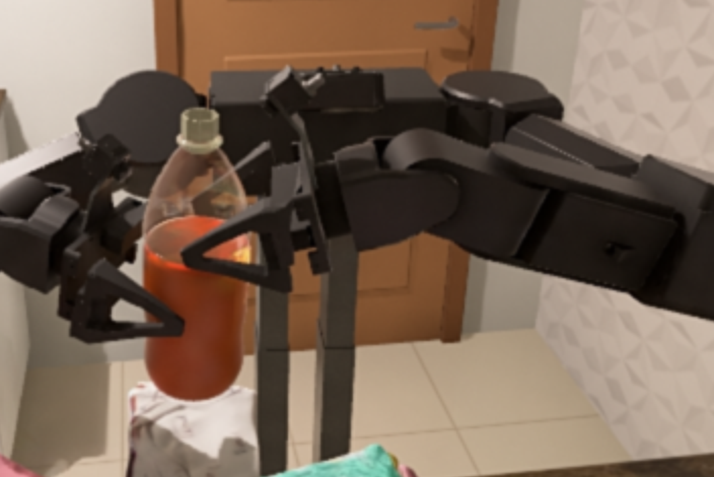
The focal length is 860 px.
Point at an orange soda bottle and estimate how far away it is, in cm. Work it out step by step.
Location: (195, 372)
Edges: (195, 107), (195, 401)
Span in pixels = 401 − 107 = 294 px
Actual span ≈ 22.9 cm
Depth = focal length × actual span ÷ span in pixels = 860 × 22.9 ÷ 294 = 67.0 cm
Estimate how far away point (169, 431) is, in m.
0.745
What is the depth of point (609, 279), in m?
0.642
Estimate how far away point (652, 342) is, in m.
2.119
